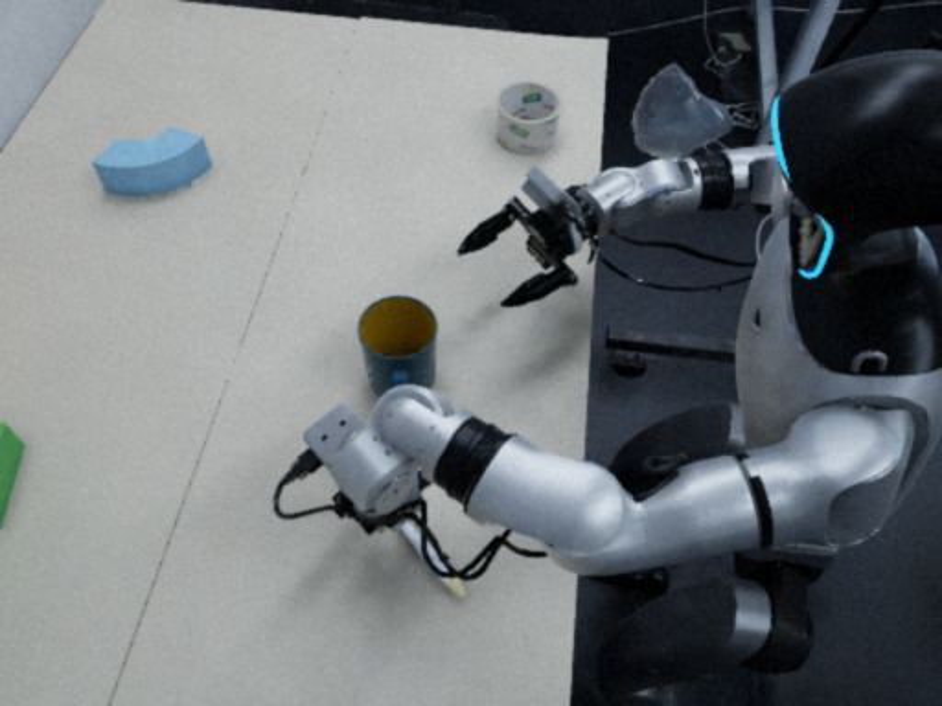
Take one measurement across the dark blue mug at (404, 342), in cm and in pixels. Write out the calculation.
Real size ≈ 7.6 cm
Opposite edges: (362, 349), (437, 338)
Size in the image = sqrt((437 - 362)^2 + (349 - 338)^2) = 76 px
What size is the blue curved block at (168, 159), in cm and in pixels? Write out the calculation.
Real size ≈ 13.8 cm
Opposite edges: (97, 174), (207, 151)
Size in the image = sqrt((207 - 97)^2 + (174 - 151)^2) = 112 px
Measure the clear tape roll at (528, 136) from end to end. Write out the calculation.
Real size ≈ 10.7 cm
Opposite edges: (522, 156), (532, 80)
Size in the image = sqrt((532 - 522)^2 + (156 - 80)^2) = 77 px
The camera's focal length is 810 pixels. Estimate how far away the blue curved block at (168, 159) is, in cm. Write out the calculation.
Depth = focal length * real size / size in the image = 810 * 13.8 / 112 = 99.8 cm
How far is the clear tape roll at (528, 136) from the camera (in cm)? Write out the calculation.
Depth = focal length * real size / size in the image = 810 * 10.7 / 77 = 112.6 cm
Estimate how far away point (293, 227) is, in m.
1.026
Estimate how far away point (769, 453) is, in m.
0.552
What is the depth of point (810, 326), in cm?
59.9
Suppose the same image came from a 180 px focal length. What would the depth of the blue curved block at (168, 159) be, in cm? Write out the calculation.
Depth = focal length * real size / size in the image = 180 * 13.8 / 112 = 22.2 cm
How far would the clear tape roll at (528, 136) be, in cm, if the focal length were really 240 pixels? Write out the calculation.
Depth = focal length * real size / size in the image = 240 * 10.7 / 77 = 33.4 cm
